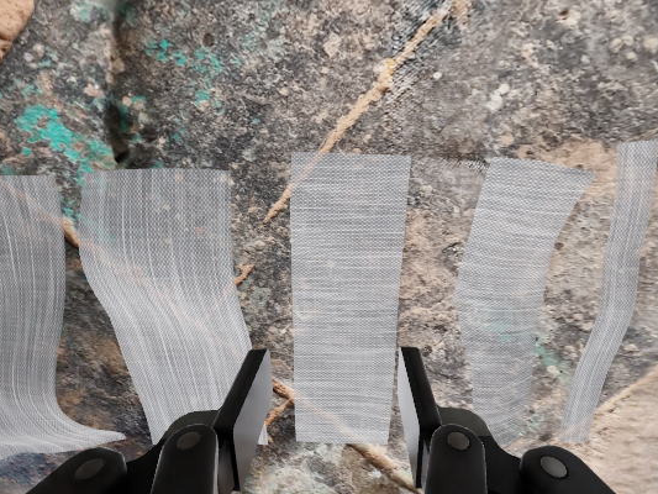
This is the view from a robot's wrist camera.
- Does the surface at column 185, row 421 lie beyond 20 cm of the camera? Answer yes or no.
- no
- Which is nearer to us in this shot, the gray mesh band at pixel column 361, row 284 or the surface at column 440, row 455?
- It's the surface at column 440, row 455.
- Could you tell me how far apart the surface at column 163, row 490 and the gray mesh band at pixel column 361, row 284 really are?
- roughly 24.2 cm
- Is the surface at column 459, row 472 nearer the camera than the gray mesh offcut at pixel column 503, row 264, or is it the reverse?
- The surface at column 459, row 472 is in front.
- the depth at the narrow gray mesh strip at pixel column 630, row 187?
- Looks like 26.3 cm.
